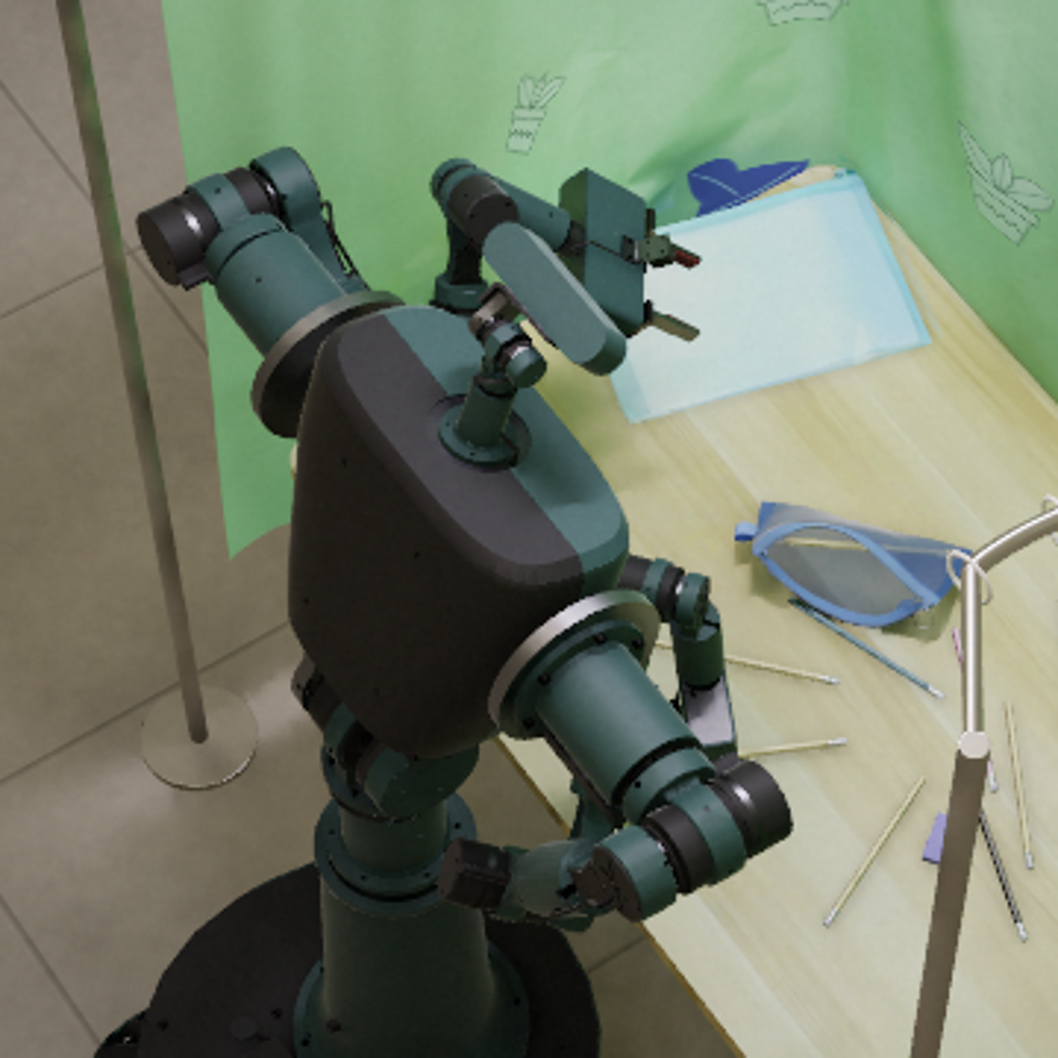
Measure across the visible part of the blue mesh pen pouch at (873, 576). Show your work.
Actual span ≈ 19.8 cm
Edges: (752, 545), (945, 595)
Span in pixels = √((945 - 752)² + (595 - 545)²) = 199 px
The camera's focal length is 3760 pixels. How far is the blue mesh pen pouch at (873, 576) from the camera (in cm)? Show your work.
Depth = focal length × actual span / span in pixels = 3760 × 19.8 / 199 = 374.1 cm
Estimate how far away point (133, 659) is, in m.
4.551
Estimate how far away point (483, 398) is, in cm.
316.2
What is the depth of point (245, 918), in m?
4.071
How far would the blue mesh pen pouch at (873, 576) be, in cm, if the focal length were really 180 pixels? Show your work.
Depth = focal length × actual span / span in pixels = 180 × 19.8 / 199 = 17.9 cm
